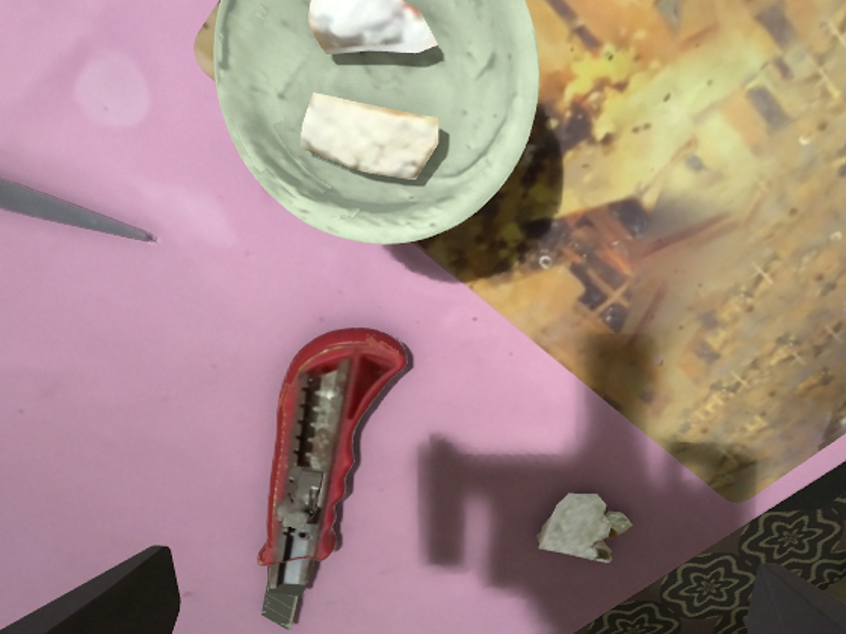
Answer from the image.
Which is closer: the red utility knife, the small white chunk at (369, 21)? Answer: The small white chunk.
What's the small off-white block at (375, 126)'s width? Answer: Approximately 0.7 inches.
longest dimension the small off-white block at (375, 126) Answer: Approximately 1.3 inches.
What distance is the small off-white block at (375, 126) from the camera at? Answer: Approximately 5.9 inches.
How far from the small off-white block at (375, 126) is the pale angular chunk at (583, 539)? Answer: Approximately 9.7 inches.
